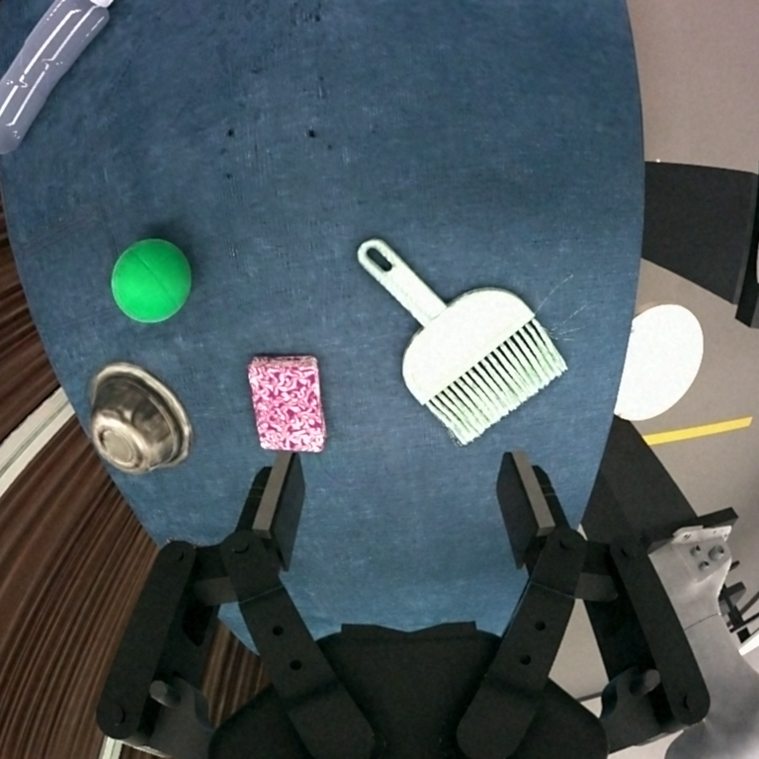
### If you want to line up with the green ball seen at <159, 287>, is it a left or a right move?
left

### How far must I translate sideways so my jaws align with the light green hand brush seen at <453, 344>? Roughly is fine.
right 0.05 m

### fingers -> pixel <83, 123>: lateral, vertical, depth? Roughly is fine.
left 0.27 m; up 0.19 m; forward 0.18 m

### What left-right and up-down translation of the end effector aligns it with pixel <312, 301>, leaving depth alone? Roughly is fine.
left 0.06 m; up 0.00 m

### how should u move the fingers to reach pixel <510, 123> (side, height, depth)
Roughly is fine.
right 0.08 m; up 0.14 m; forward 0.18 m

